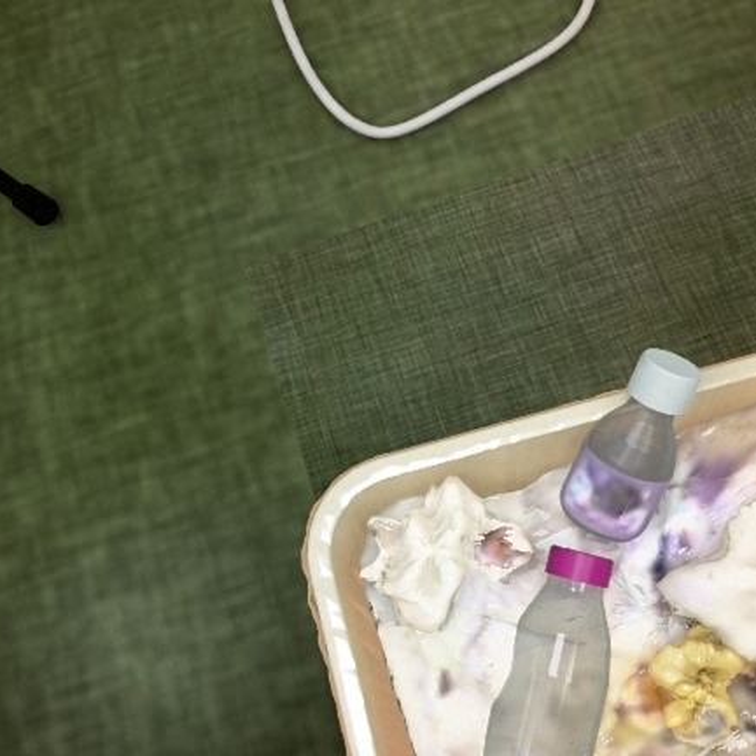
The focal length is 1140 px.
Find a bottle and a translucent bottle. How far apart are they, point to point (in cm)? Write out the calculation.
Bottle: pixel (622, 482), depth ~ 59.8 cm
Translucent bottle: pixel (541, 678), depth ~ 58.6 cm
Gap in the image plane ~ 10.9 cm
Depth gap = 59.8 - 58.6 = 1.2 cm
Total distance = sqrt(gap in the image plane**2 + depth gap**2) = sqrt(10.9**2 + 1.2**2) = 11.0 cm
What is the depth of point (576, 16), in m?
1.156
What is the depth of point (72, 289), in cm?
111.1
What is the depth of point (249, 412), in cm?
104.1
